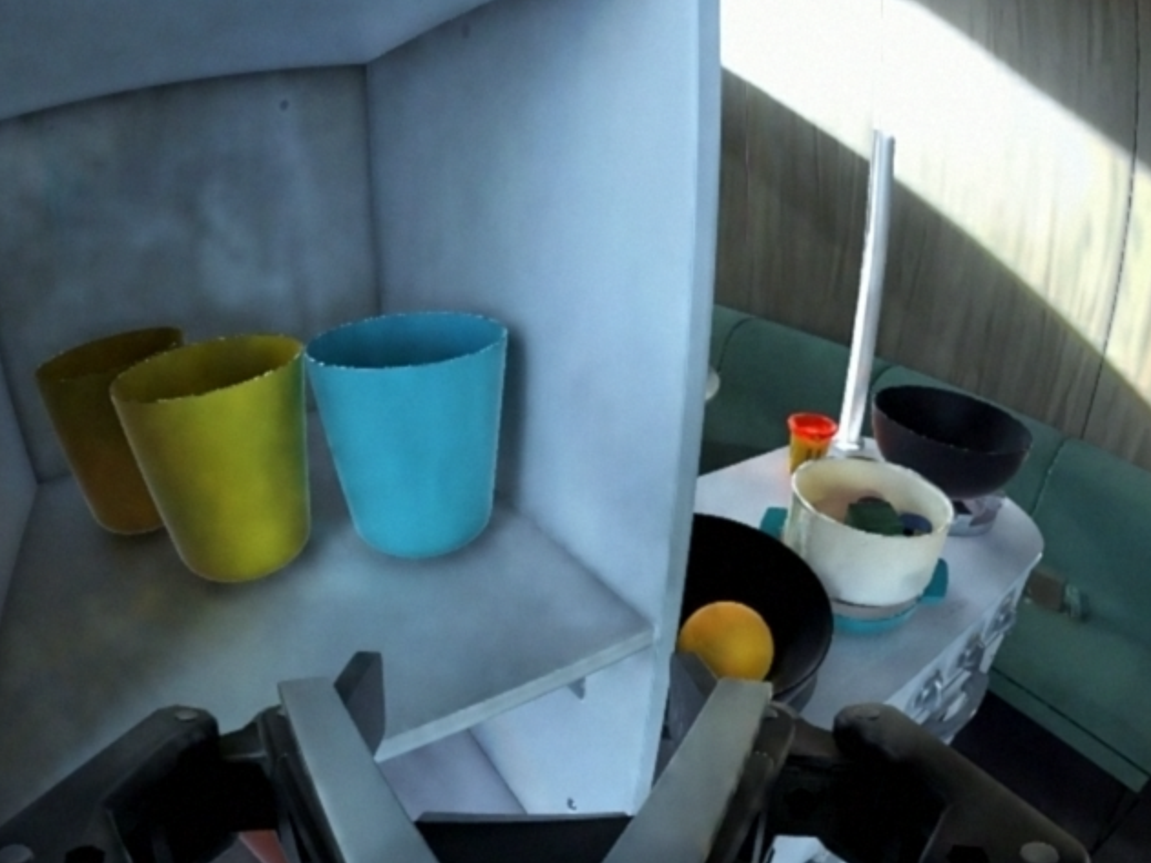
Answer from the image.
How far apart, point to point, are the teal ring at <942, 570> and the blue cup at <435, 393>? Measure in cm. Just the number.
42.6

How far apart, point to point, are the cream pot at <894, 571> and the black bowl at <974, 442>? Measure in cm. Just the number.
32.4

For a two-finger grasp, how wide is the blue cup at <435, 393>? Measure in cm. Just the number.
6.3

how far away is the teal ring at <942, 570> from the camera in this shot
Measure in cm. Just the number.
44.3

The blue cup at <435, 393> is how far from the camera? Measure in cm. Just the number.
21.7

